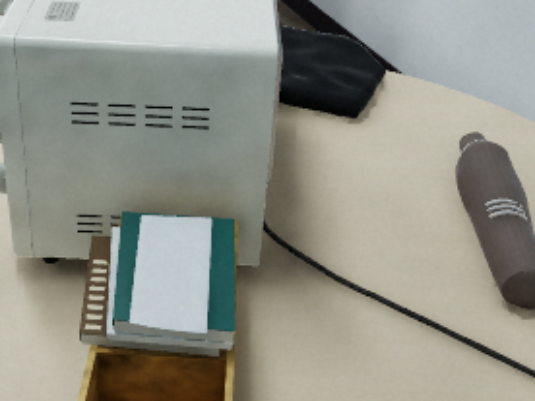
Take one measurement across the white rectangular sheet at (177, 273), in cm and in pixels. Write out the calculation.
True size ≈ 6.3 cm
Edge pixels: (135, 271), (208, 275)
Size in pixels = √((208 - 135)² + (275 - 271)²) = 73 px
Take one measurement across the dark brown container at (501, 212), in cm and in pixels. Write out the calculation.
True size ≈ 6.6 cm
Edge pixels: (475, 232), (528, 210)
Size in pixels = √((528 - 475)² + (232 - 210)²) = 57 px
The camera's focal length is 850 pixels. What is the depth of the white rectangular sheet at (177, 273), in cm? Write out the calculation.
Distance from the camera = focal length · true size / size in pixels = 850 · 6.3 / 73 = 73.4 cm
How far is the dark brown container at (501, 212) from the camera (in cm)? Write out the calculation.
Distance from the camera = focal length · true size / size in pixels = 850 · 6.6 / 57 = 98.4 cm
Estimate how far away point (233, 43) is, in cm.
77.8
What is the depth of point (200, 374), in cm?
70.8
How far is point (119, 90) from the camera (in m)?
0.793
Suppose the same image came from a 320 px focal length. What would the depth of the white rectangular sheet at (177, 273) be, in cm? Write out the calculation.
Distance from the camera = focal length · true size / size in pixels = 320 · 6.3 / 73 = 27.6 cm
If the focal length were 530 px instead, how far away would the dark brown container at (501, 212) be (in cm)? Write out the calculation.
Distance from the camera = focal length · true size / size in pixels = 530 · 6.6 / 57 = 61.4 cm
